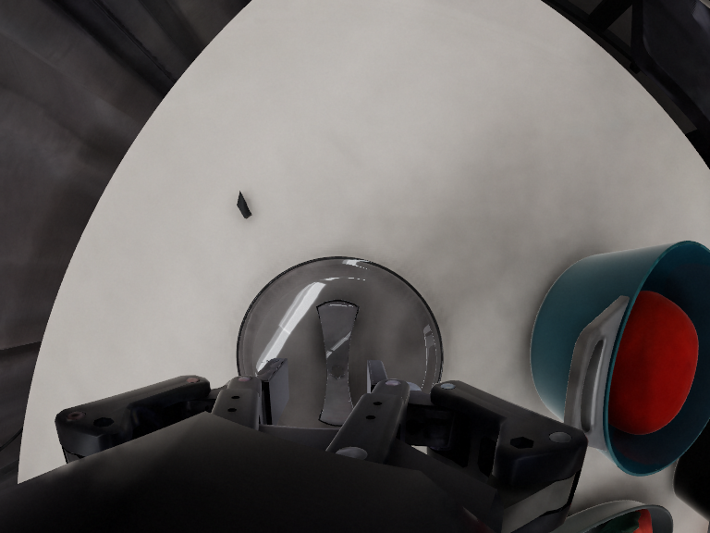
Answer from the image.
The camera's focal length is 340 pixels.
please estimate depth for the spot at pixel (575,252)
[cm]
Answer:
About 18.1cm
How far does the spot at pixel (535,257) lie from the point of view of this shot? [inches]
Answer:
About 7.1in
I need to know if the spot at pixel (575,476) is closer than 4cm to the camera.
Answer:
No
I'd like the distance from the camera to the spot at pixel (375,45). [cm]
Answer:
About 18.3cm
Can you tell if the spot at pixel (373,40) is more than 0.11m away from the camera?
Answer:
Yes
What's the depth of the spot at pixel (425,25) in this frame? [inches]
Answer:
About 7.2in
